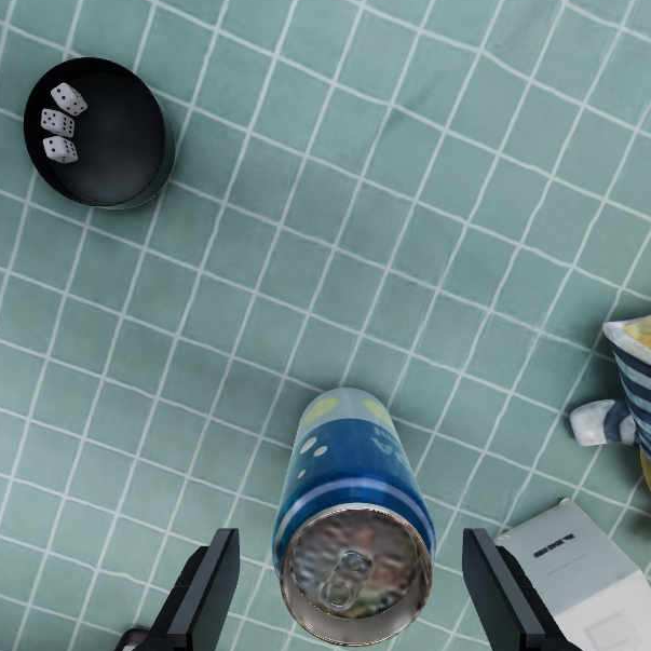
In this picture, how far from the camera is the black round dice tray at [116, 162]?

198 mm

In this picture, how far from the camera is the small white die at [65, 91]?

182 mm

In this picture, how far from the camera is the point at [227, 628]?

254 mm

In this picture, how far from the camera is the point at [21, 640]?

262 mm

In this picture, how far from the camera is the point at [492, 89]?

183 mm

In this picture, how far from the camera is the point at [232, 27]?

187 mm

